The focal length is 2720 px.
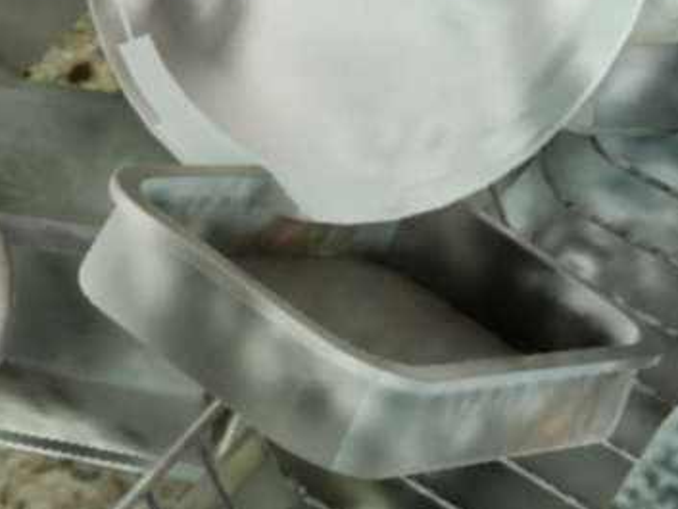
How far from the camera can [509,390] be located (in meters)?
0.844

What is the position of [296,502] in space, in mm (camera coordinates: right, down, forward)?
(-16, 93, 1016)

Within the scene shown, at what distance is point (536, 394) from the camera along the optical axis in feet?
2.823

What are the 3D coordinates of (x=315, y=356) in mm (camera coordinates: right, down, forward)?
(-7, 29, 788)

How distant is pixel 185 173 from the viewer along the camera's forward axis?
2.836 ft

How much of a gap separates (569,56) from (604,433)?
0.135m

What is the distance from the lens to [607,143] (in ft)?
3.605

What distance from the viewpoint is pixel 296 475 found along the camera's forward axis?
1.023 m

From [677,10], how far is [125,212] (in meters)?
0.295

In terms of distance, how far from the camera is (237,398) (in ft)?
2.626

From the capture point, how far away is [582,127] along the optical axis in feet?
3.487

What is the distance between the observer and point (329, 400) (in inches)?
31.01

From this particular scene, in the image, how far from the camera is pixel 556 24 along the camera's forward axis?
864 mm

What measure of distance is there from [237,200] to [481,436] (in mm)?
120

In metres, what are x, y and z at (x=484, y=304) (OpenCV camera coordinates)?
(0.051, 0.018, 0.967)
